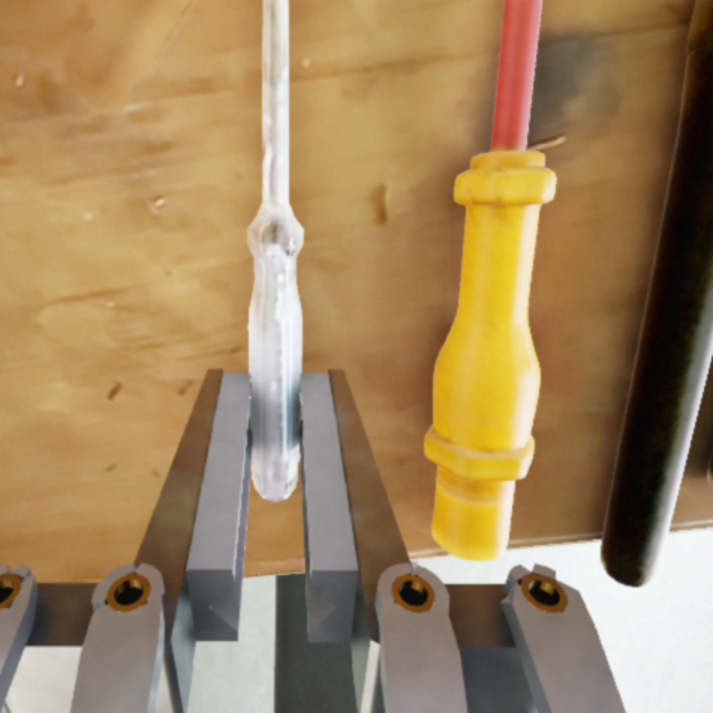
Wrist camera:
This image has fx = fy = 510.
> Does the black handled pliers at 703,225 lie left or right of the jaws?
That's right.
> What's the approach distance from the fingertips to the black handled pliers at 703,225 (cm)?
Roughly 2.3 cm ahead of the tips.
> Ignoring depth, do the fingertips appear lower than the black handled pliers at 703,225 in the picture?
Yes.
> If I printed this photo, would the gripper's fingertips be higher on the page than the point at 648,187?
No.
